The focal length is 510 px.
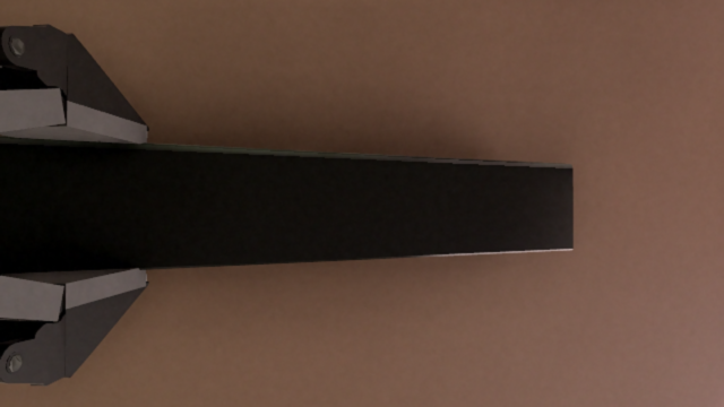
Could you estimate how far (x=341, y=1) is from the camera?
8.50 inches

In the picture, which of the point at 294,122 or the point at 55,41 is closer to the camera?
the point at 55,41

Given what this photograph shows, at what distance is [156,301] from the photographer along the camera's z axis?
0.185 m

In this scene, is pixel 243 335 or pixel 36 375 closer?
pixel 36 375

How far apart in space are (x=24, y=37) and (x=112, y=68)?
76 millimetres

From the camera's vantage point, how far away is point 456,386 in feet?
0.786

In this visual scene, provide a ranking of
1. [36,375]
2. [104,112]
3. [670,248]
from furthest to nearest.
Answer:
[670,248]
[104,112]
[36,375]

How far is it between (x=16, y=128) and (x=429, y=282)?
0.173 meters

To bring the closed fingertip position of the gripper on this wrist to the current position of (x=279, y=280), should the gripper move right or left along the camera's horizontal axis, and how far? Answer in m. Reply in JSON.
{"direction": "right", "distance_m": 0.046}

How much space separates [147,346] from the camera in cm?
18.4

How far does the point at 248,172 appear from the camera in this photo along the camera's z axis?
0.164 meters

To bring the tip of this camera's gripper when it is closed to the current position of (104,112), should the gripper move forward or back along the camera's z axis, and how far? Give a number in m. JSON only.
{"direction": "back", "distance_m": 0.023}

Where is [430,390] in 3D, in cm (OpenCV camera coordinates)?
(3.2, 8.6, 23.4)

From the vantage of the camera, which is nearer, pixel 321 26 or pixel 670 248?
pixel 321 26

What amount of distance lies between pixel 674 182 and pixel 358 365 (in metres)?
0.225

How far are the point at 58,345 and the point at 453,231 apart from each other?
134mm

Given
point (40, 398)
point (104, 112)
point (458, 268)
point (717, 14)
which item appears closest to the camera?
point (104, 112)

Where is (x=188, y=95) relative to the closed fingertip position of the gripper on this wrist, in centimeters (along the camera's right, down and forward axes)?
(1.4, -4.1, 3.3)

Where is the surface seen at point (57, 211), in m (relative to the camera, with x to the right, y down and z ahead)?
(-0.085, 0.002, 0.142)

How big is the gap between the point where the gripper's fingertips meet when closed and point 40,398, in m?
0.072

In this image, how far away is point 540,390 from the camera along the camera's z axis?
0.261m

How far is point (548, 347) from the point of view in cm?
26.3

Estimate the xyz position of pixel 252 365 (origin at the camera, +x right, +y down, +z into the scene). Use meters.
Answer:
(-0.043, 0.064, 0.200)

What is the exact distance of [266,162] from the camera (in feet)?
0.546

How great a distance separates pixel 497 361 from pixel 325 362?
9.1 centimetres

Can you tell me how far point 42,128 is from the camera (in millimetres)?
122

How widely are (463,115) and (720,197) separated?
0.202 m
